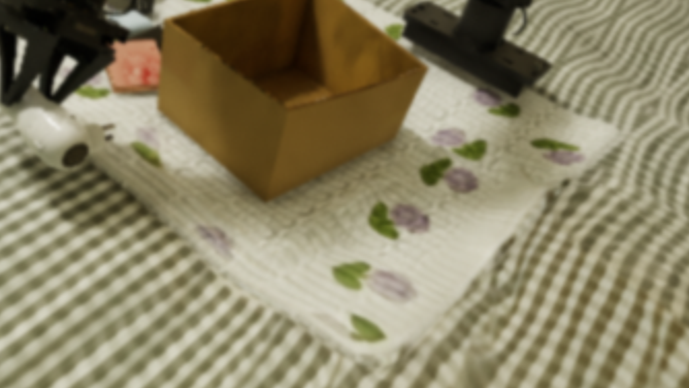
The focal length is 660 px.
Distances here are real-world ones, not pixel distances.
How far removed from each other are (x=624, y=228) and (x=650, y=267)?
0.054m

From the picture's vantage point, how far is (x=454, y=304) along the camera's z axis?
1.932 feet

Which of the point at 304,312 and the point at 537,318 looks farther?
the point at 537,318

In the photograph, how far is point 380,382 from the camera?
492 millimetres

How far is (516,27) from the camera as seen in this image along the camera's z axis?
3.523 feet

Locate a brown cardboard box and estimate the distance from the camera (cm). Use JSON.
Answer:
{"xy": [333, 69], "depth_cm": 81.7}

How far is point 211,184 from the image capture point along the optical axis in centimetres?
65.6

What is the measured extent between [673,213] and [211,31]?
52.3 cm

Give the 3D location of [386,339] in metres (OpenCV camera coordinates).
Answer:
(0.033, 0.115, 0.525)

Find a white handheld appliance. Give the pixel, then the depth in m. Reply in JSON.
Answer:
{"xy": [44, 116], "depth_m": 0.520}

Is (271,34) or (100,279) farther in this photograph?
(271,34)

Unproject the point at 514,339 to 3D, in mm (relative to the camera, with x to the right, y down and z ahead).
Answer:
(141, 122, 569)

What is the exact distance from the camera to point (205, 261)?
1.854 feet

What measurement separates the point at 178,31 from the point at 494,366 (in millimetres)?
426

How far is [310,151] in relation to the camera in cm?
65.9

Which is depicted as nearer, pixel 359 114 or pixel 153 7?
pixel 359 114

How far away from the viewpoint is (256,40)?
77.9 cm

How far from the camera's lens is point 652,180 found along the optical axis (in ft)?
2.644

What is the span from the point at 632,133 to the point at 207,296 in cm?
60.4
